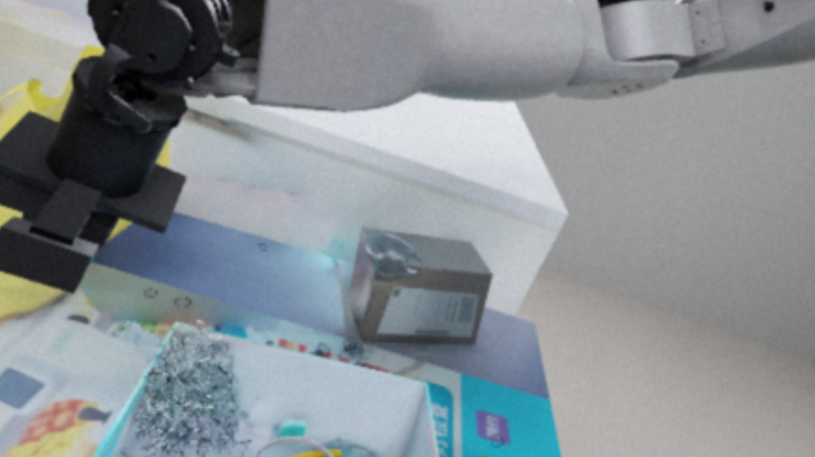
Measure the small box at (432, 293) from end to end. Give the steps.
Real size ≈ 19.6 cm
Endpoints: (350, 282), (486, 301)
Apparent size = sqrt((486 - 350)^2 + (301 - 282)^2) = 137 px
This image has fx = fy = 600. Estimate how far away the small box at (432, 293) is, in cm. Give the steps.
Depth = focal length * real size / apparent size = 600 * 19.6 / 137 = 85.8 cm
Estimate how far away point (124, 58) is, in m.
0.318
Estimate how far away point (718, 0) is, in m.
0.593
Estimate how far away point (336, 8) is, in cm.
36.1
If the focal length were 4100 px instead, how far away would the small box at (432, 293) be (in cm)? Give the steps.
Depth = focal length * real size / apparent size = 4100 * 19.6 / 137 = 586.6 cm
